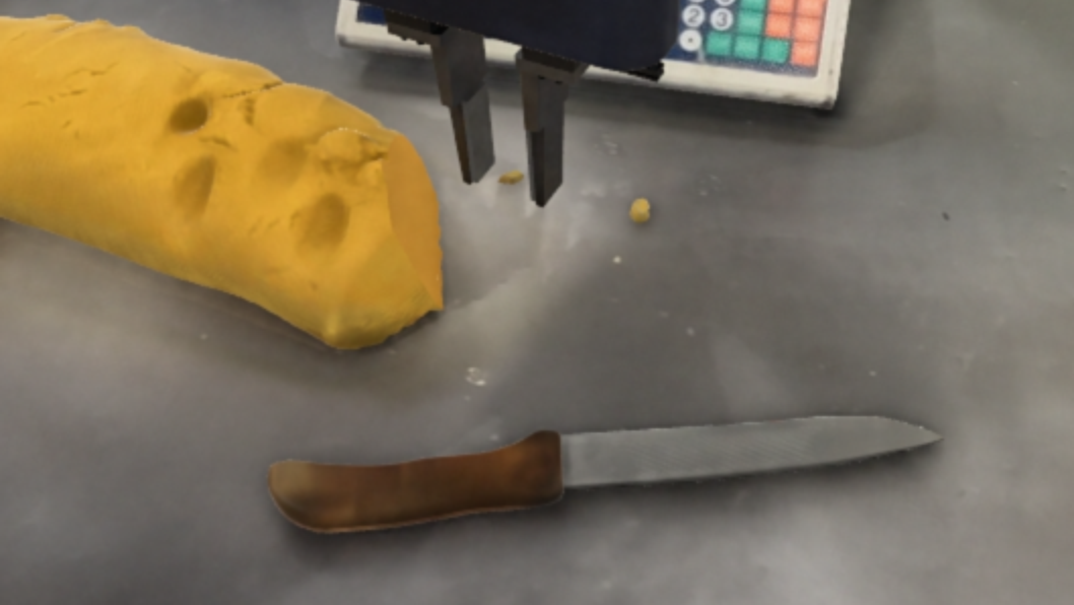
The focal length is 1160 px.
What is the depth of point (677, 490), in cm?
54.2
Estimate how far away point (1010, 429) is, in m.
0.570
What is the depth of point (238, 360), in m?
0.588
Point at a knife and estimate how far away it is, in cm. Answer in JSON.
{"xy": [441, 486], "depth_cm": 51.9}
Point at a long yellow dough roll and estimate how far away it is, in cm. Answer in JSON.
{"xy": [102, 151], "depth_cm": 60.9}
